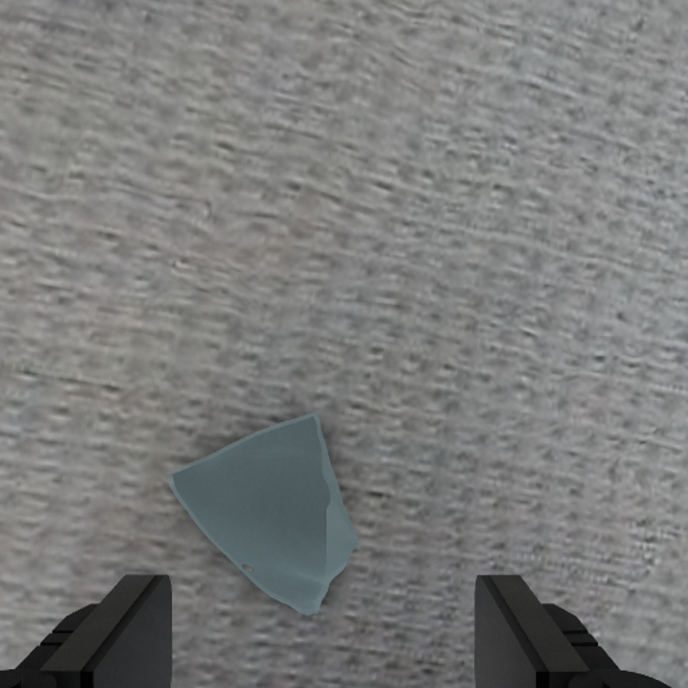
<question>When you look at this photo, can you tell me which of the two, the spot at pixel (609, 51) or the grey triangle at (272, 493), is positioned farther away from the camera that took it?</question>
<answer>My answer is the spot at pixel (609, 51).</answer>
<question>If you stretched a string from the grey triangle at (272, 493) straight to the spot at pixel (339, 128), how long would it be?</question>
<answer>approx 10.6 centimetres</answer>
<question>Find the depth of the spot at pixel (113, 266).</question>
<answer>The spot at pixel (113, 266) sits about 20.0 centimetres away.</answer>
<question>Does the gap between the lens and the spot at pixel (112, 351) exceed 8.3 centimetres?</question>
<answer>yep</answer>
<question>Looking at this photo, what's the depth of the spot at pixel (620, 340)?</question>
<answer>That's 22.8 centimetres.</answer>
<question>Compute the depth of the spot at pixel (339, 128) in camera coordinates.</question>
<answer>About 21.1 centimetres.</answer>
